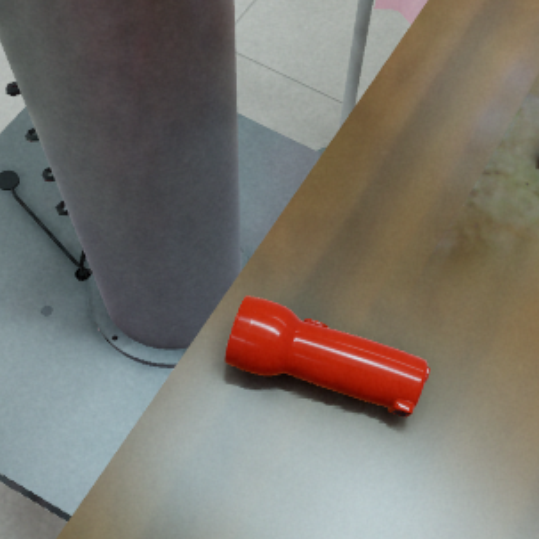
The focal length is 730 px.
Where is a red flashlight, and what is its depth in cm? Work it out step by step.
Pixel: (258, 321)
Edges: (232, 327), (421, 390)
Apparent size = √((421 - 232)² + (390 - 327)²) = 199 px
Real size ≈ 11.6 cm
Depth = focal length × real size / apparent size = 730 × 11.6 / 199 = 42.6 cm
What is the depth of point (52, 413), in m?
0.777
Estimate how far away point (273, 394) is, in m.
0.453
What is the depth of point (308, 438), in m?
0.444
